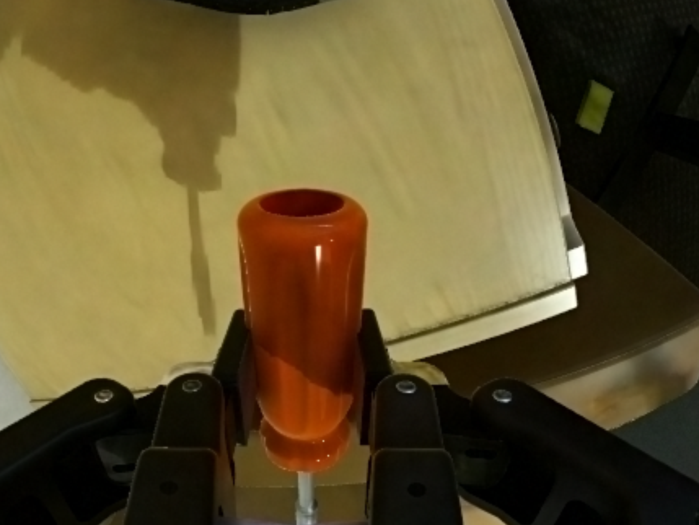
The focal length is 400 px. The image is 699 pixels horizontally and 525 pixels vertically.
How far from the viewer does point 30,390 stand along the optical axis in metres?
0.346

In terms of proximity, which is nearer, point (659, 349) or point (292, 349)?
point (292, 349)

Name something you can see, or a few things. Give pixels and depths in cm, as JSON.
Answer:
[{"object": "yellow sponge", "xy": [590, 114], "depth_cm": 79.4}, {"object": "orange handled screwdriver", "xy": [282, 307], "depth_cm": 8.8}]

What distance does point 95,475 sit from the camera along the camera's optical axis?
69 millimetres

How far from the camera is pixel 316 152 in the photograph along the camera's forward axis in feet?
0.661

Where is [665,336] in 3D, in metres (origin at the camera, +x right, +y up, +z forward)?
(0.277, -0.072, 0.274)

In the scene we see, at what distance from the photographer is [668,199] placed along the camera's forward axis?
2.871ft

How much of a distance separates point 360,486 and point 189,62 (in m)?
0.830

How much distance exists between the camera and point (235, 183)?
21.3 centimetres

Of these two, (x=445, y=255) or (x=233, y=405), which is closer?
(x=233, y=405)

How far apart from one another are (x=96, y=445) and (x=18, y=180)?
27.8cm

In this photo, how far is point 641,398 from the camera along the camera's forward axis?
30.0 centimetres

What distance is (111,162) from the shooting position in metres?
0.214

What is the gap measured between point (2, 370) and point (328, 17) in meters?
0.505

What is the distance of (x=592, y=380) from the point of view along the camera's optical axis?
294mm

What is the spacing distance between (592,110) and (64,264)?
102.6 cm

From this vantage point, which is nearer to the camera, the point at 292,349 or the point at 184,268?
the point at 292,349

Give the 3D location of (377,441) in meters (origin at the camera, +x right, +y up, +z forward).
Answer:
(0.005, -0.030, 0.063)
